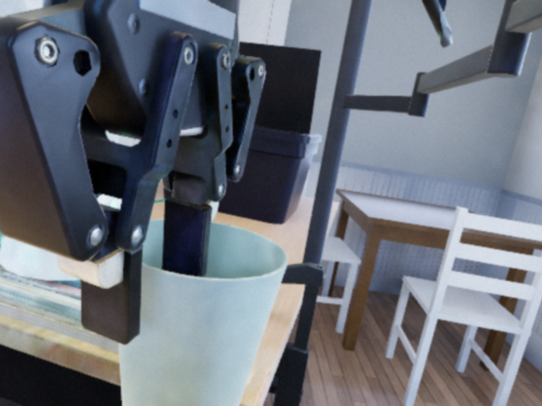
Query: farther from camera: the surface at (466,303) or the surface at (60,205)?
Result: surface at (466,303)
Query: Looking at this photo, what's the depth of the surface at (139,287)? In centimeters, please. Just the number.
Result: 13.6
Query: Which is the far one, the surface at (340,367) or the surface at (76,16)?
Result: surface at (340,367)
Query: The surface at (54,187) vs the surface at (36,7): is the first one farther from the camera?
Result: nope
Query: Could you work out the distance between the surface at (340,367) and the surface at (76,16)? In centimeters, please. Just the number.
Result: 208.1
